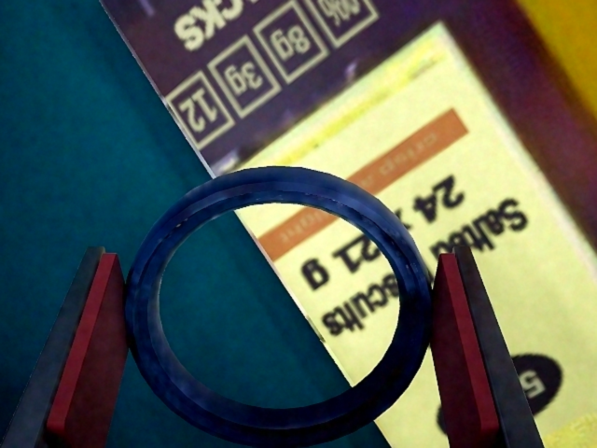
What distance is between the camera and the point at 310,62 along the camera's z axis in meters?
0.20

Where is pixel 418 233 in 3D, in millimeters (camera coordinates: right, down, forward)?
(38, 3, 201)

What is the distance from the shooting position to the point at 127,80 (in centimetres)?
24.1

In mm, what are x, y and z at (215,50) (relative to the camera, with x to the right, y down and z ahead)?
(-27, -56, 209)

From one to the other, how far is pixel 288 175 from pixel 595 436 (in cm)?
13.6

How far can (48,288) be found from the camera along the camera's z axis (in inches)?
10.22

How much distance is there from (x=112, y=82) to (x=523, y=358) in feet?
0.57

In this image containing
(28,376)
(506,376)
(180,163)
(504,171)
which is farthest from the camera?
(28,376)

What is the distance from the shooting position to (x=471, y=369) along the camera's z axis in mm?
114

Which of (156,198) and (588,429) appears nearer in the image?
(588,429)

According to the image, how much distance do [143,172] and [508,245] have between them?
0.14 meters

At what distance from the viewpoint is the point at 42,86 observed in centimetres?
24.9

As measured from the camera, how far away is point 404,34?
19.6 centimetres

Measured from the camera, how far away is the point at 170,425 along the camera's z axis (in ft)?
0.84

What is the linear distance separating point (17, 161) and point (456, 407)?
204 mm

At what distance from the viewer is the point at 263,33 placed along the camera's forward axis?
20.5 centimetres

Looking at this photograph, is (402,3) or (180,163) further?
(180,163)
